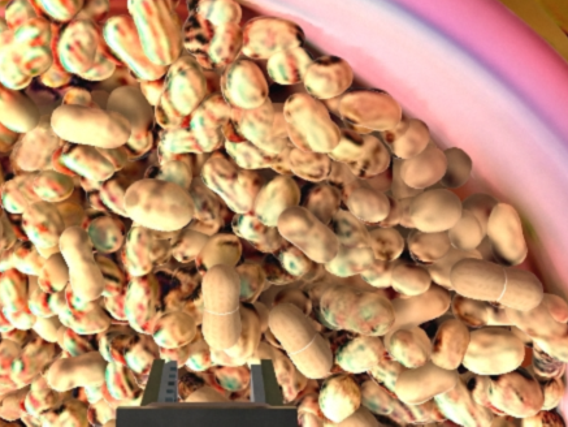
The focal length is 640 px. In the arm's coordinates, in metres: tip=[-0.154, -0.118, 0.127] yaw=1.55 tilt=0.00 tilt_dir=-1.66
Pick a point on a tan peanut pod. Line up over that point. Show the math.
Tan peanut pod: pixel (216, 298)
Going straight down, the gripper lands at: (213, 347)
Offset right in the image ≈ 0.002 m
Offset up in the image ≈ 0.020 m
Image right, in the arm's axes = (cos(yaw), sin(yaw)) = (cos(1.55), sin(1.55)) = (0.021, 1.000)
Image up, in the arm's axes = (-sin(yaw), cos(yaw)) = (-1.000, 0.021)
Move = offset right × image right + offset up × image up = 0.002 × (0.021, 1.000) + 0.020 × (-1.000, 0.021) = (-0.020, 0.002) m
Goal = tip + move = (-0.154, -0.118) + (-0.020, 0.002) = (-0.174, -0.116) m
Distance to move = √((-0.020)² + 0.002²) = 0.02010 m
Lined up before moving (within 0.02 m)? 0.02010 ≥ 0.02, so no
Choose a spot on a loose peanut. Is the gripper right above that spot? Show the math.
Loose peanut: pixel (109, 133)
Going straight down, the gripper lands at: (213, 347)
Offset right in the image ≈ -0.034 m
Offset up in the image ≈ 0.077 m
Image right, in the arm's axes = (cos(yaw), sin(yaw)) = (cos(1.55), sin(1.55)) = (0.021, 1.000)
Image up, in the arm's axes = (-sin(yaw), cos(yaw)) = (-1.000, 0.021)
Move = offset right × image right + offset up × image up = -0.034 × (0.021, 1.000) + 0.077 × (-1.000, 0.021) = (-0.078, -0.032) m
Goal = tip + move = (-0.154, -0.118) + (-0.078, -0.032) = (-0.232, -0.150) m
Distance to move = √((-0.078)² + (-0.032)²) = 0.084 m
Lined up (within 0.02 m)? 0.084 ≥ 0.02, so no
